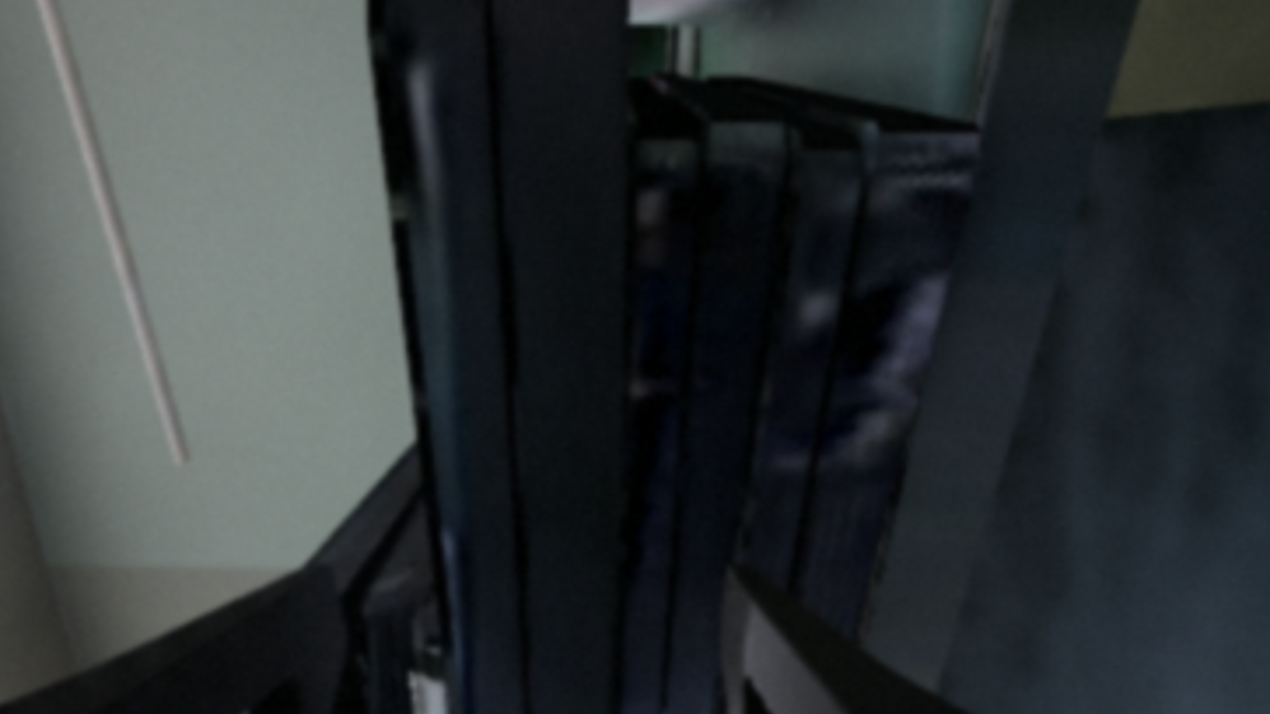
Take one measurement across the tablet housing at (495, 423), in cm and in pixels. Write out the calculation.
True size ≈ 2.7 cm
Edge pixels: (412, 423), (621, 423)
Apparent size = 621 - 412 = 209 px
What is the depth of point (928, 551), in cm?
15.1
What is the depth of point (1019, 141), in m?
0.12
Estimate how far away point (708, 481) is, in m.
0.14
